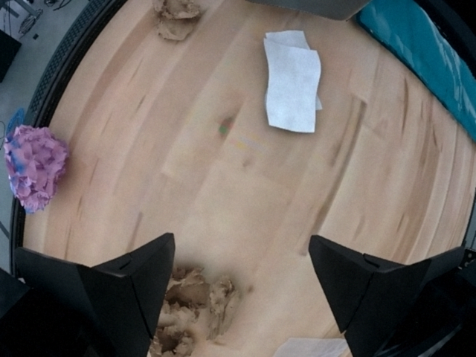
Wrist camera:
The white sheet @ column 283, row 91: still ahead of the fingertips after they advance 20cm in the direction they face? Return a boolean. false
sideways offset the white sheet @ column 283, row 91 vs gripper 5cm to the right
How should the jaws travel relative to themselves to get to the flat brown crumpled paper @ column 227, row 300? 1cm to the left, 10cm down and 5cm forward
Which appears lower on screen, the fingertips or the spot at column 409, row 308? the spot at column 409, row 308
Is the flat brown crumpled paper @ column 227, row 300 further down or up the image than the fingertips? down
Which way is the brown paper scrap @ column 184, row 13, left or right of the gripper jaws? left
